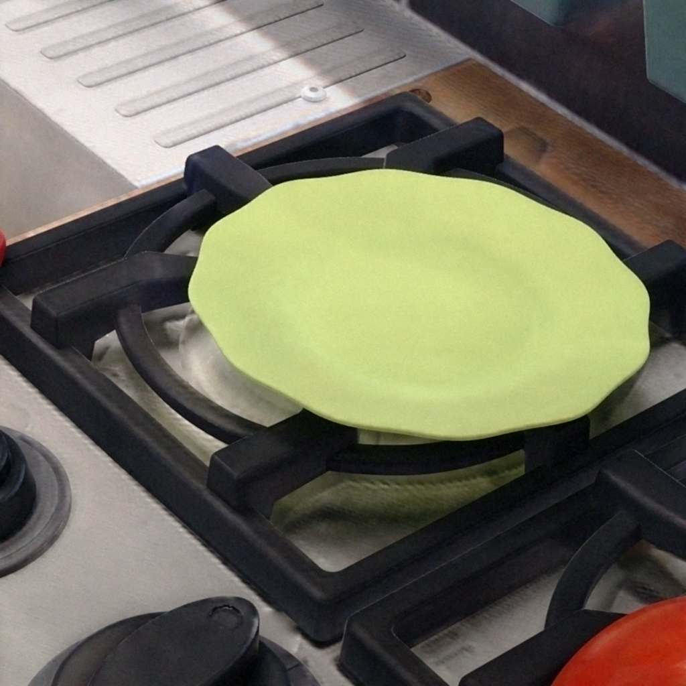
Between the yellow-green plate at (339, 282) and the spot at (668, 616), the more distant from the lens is the yellow-green plate at (339, 282).
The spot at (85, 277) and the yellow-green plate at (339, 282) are 0.056 metres apart.
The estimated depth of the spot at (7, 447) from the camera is 0.446 metres.
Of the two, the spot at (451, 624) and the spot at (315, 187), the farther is the spot at (315, 187).
